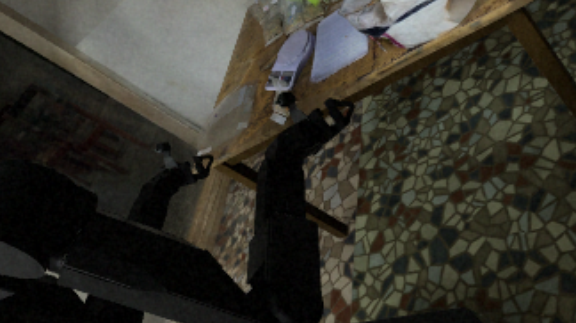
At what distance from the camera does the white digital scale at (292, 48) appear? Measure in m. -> Around 1.57 m
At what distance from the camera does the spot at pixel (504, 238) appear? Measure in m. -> Around 1.53 m
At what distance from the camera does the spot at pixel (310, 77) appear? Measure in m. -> Around 1.47 m
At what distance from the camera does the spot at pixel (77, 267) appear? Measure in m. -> Around 0.63 m
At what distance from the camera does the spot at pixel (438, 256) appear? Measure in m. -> Around 1.70 m
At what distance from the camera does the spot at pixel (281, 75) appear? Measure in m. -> Around 1.57 m
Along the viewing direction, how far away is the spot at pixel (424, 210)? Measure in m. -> Around 1.85 m
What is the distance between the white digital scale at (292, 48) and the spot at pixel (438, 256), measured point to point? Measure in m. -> Around 0.91 m
